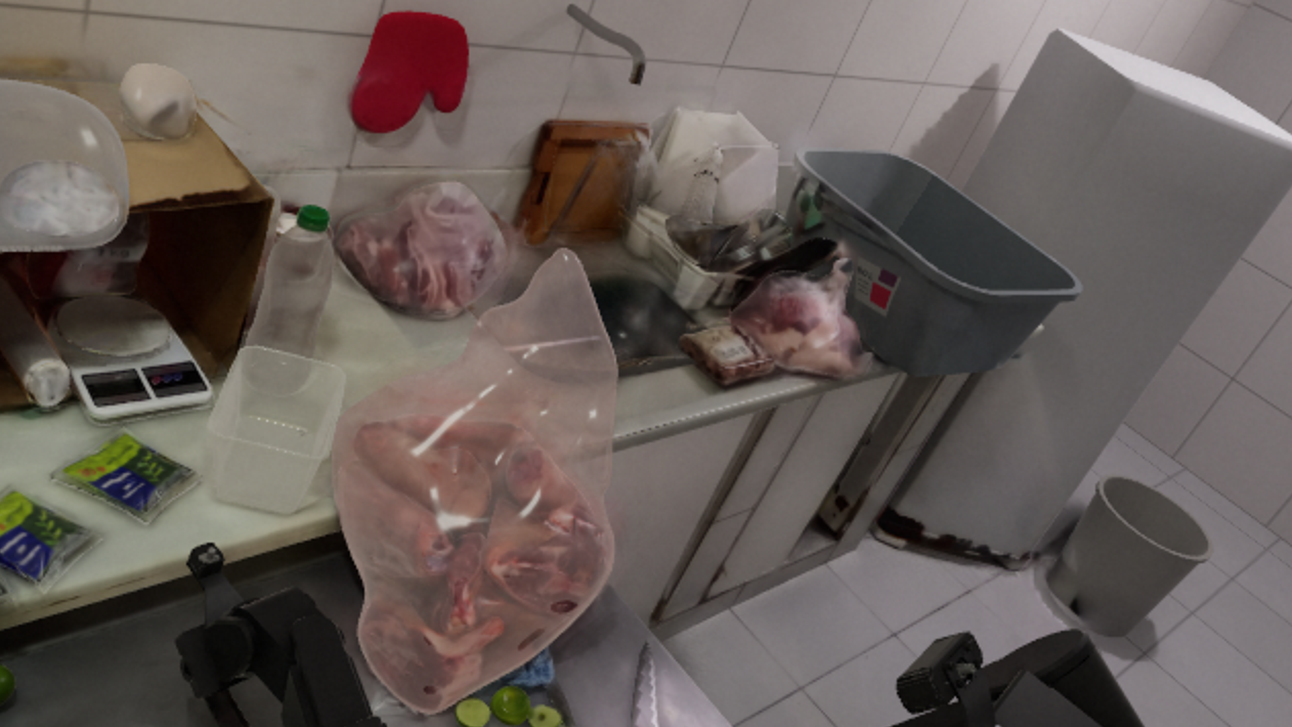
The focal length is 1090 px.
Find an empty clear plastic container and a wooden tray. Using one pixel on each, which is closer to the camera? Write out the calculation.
Empty clear plastic container: pixel (250, 435), depth ≈ 142.7 cm
Wooden tray: pixel (605, 181), depth ≈ 227.3 cm
Comparison: 142.7 < 227.3
Answer: empty clear plastic container
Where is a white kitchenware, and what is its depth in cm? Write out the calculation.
Location: (695, 154)
Opposite edges: (647, 162), (777, 172)
Apparent span = √((777 − 647)² + (172 − 162)²) = 130 px
Physical span ≈ 29.5 cm
Distance from the camera = focal length × physical span / apparent span = 1090 × 29.5 / 130 = 247.3 cm
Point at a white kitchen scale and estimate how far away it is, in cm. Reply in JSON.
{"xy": [107, 361], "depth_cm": 139.9}
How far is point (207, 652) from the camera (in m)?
1.069
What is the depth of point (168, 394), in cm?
140.3
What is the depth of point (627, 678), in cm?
144.5
